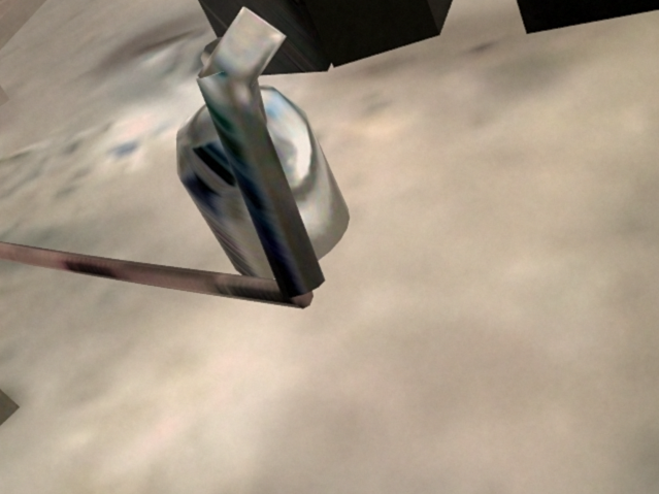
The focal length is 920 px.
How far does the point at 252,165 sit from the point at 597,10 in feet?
1.253

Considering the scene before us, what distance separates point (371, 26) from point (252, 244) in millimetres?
323

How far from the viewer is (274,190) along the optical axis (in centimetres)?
57.5

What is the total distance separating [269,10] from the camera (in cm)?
89.1

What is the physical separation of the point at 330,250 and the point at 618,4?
333 millimetres

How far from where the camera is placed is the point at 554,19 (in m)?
0.799

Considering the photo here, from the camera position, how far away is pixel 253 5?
897 millimetres

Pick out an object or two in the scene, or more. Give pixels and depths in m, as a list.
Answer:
- silver spray gun (258, 157): 0.568 m

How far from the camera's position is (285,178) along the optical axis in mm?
582

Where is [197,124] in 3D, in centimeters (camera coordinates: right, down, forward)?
(-9.3, -8.6, 64.2)

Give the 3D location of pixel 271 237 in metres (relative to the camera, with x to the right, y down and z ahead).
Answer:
(-0.037, -0.006, 0.584)

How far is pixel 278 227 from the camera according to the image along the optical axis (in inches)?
22.85

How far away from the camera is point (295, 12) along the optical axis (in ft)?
2.888

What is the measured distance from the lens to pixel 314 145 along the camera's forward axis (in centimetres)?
65.8

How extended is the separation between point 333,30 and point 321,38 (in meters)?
0.016
